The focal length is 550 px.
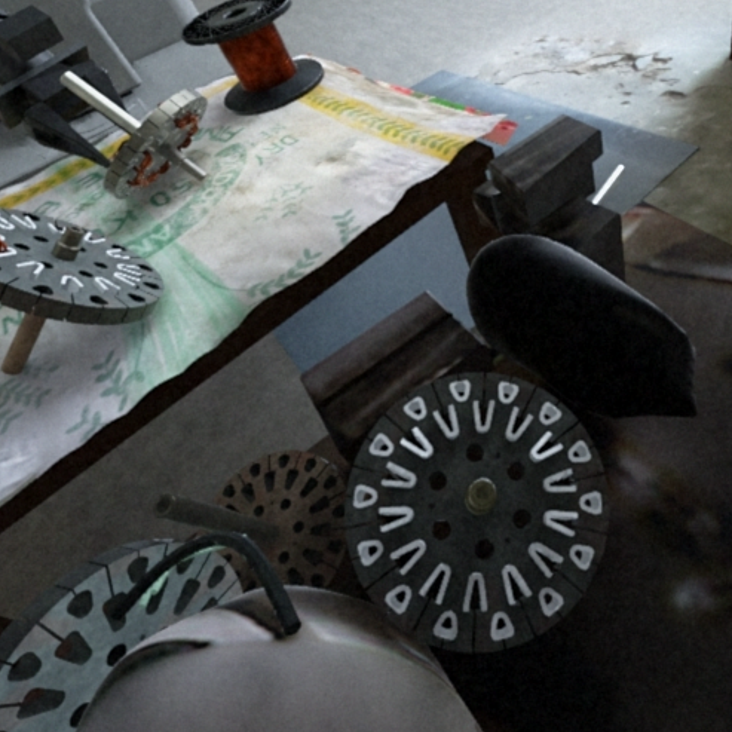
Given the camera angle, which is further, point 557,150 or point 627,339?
point 557,150

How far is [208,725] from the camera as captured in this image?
0.730 feet

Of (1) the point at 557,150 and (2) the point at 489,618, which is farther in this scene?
(1) the point at 557,150

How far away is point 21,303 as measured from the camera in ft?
1.275

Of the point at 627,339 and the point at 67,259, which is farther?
the point at 67,259

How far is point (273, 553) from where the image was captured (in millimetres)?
387

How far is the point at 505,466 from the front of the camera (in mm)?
263

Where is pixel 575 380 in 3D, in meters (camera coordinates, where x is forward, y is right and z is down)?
(0.294, 0.122, 0.008)

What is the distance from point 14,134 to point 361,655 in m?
1.068

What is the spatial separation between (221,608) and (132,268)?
284 mm

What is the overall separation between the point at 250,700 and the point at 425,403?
13.2cm

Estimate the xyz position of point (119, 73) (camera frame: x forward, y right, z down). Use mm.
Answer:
(950, -362, -467)

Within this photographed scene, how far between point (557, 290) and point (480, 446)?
0.357ft

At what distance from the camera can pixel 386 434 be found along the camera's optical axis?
27.9 centimetres

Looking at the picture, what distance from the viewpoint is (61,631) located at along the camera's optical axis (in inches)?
11.42

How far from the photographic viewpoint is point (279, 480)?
408mm

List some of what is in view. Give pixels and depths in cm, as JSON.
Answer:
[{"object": "glossy black rounded casing", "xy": [645, 368], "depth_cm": 27.6}, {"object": "black wire spool", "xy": [259, 57], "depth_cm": 61.2}, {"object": "dark metal machine block", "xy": [523, 195], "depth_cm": 31.6}]

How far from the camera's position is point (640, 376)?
10.86 inches
